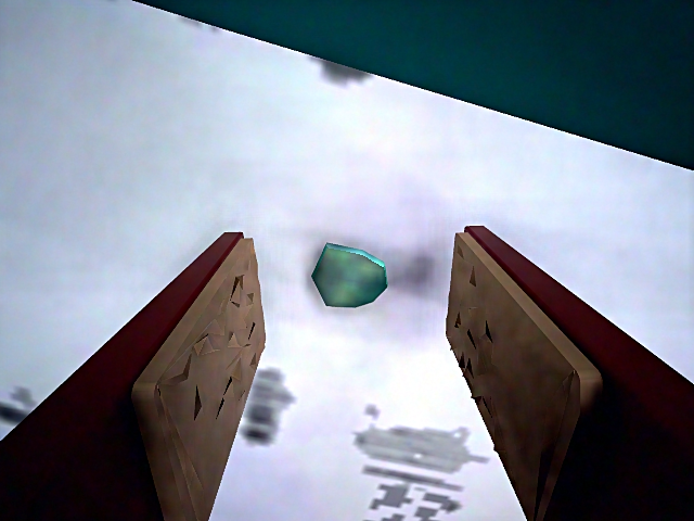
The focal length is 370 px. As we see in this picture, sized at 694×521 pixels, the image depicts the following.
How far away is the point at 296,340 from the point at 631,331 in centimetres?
7.8

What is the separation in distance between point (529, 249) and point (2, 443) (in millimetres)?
83

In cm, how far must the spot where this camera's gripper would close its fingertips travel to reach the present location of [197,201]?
3.6

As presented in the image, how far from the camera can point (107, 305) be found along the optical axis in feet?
0.273

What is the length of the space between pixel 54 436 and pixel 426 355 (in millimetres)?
75

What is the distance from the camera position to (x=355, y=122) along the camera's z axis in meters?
0.068

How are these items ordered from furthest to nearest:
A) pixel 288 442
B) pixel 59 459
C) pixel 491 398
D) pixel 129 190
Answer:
pixel 288 442, pixel 129 190, pixel 491 398, pixel 59 459

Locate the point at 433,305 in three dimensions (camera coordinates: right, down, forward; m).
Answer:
(0.019, 0.010, 0.084)

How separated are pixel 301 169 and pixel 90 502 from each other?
57 mm

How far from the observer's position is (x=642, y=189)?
0.073 metres

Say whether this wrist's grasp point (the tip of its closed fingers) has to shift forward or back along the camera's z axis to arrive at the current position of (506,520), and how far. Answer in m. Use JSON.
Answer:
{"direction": "forward", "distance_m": 0.043}

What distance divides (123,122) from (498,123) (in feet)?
0.225

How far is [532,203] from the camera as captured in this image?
74 mm

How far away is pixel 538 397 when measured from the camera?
3.8 cm

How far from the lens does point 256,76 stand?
6.5 cm

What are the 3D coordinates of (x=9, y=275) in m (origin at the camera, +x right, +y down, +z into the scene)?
(-0.073, 0.003, 0.080)

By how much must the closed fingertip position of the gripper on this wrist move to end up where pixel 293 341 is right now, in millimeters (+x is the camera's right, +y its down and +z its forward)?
(-14, 14, 16)

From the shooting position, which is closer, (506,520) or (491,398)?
(491,398)

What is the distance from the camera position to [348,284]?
76 millimetres

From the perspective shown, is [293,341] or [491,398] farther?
[293,341]

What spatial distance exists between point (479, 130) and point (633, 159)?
0.031m

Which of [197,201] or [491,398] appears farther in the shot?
[197,201]

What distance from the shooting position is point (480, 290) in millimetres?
54

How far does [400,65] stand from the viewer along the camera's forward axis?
0.067 metres

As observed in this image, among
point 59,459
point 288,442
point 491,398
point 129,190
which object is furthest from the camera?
point 288,442

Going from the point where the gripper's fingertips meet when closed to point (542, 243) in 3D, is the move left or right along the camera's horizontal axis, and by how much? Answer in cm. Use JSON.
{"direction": "right", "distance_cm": 3.9}

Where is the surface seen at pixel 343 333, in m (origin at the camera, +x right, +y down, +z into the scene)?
(-0.001, 0.017, 0.087)
